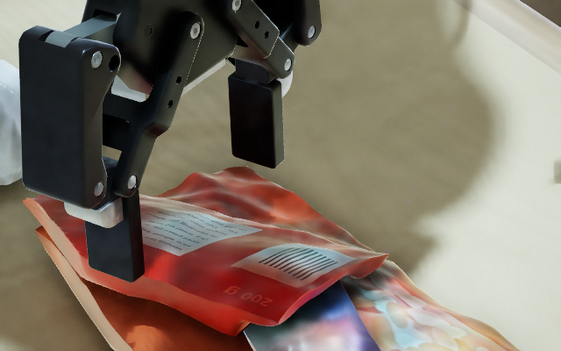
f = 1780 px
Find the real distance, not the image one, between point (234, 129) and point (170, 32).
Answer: 3.9 inches
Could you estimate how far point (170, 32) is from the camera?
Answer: 24.4 inches
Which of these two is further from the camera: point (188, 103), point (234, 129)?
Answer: point (188, 103)
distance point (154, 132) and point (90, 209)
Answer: 1.4 inches
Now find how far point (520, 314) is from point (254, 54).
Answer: 5.7 inches
